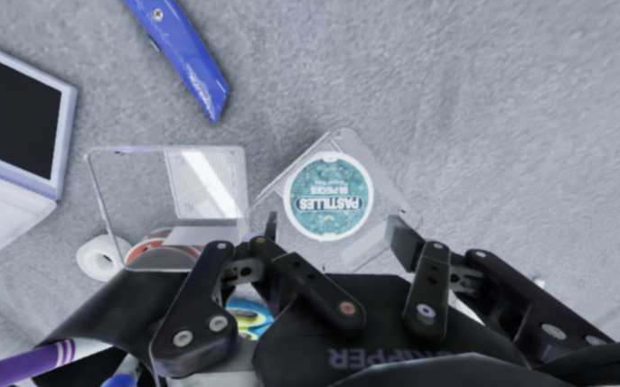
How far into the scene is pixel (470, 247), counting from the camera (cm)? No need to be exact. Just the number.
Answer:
28
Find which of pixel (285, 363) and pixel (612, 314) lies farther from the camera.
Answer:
pixel (612, 314)
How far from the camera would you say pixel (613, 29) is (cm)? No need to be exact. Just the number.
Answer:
21
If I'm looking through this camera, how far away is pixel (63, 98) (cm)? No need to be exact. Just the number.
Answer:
19
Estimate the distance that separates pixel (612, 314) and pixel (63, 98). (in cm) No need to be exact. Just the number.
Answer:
69
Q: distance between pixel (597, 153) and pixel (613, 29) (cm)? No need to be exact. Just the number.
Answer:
11
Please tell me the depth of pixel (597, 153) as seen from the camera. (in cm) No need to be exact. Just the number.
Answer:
25
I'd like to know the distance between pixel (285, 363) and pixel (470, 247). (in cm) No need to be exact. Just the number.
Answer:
30
